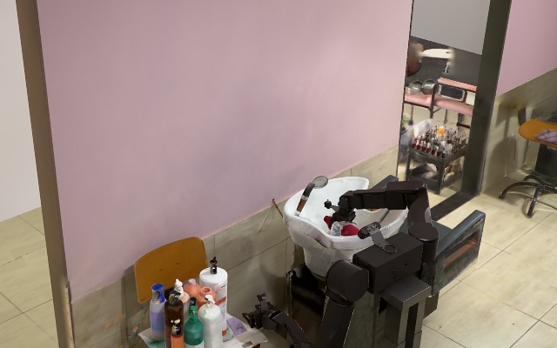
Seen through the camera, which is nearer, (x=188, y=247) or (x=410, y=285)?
(x=410, y=285)

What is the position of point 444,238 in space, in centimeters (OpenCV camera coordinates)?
(81.5, 31.9, 369.8)

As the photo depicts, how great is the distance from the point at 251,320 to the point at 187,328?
25.1 centimetres

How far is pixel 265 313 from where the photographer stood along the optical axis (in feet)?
9.725

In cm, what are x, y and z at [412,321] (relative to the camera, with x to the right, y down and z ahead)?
(49.7, 54.9, 280.0)

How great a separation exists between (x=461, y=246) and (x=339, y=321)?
1.455 metres

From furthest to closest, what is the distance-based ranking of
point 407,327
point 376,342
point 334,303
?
point 376,342 → point 407,327 → point 334,303

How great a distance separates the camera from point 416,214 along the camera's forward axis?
3.008 m

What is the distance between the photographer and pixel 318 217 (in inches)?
141.94

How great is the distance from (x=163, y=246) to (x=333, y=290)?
85.4 centimetres

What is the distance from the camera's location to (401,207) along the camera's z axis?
3.208m

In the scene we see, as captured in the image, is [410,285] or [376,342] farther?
[376,342]

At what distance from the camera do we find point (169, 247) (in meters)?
3.175

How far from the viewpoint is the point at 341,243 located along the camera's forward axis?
10.369ft

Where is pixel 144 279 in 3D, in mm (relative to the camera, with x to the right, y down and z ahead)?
(-554, 436, 3098)

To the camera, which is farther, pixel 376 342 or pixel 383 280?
pixel 376 342

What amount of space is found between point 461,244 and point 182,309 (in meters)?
1.635

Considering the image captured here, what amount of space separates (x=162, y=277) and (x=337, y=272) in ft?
2.936

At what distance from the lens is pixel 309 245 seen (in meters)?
3.324

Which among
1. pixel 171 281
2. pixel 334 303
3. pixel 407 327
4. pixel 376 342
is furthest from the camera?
pixel 376 342

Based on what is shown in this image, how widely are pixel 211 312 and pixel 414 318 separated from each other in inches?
31.27

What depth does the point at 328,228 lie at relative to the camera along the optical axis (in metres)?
3.444

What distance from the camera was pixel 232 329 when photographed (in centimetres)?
317.4
